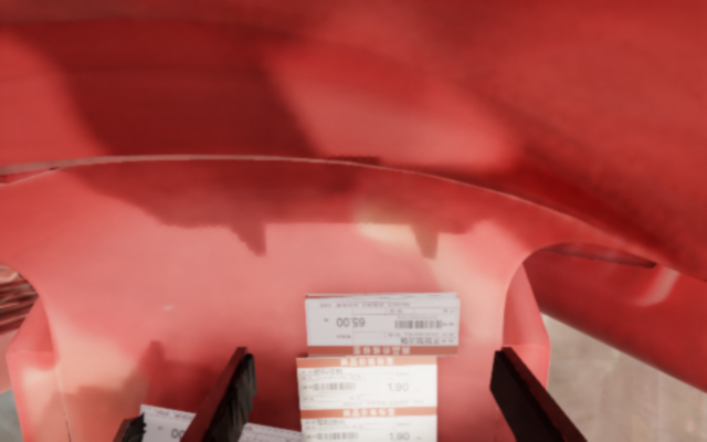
> Distance from camera: which is greater, the spot at pixel (233, 25) or the spot at pixel (177, 267)?
The spot at pixel (177, 267).
> How far away does the spot at pixel (96, 419) sit from the point where this was shot in mm?
~212 millimetres.
> Give me the depth of the spot at pixel (684, 378). Use mm.
~197 millimetres.
> How far is the spot at pixel (502, 295) from me, looking through this camera in mm?
~196 millimetres.
> Relative to the camera, is the spot at pixel (600, 435) farther off than the spot at pixel (307, 212)? Reply YES or NO.
YES.
> How far do you reckon the spot at pixel (177, 267) is from the spot at pixel (233, 25) in mm?
~173 millimetres.
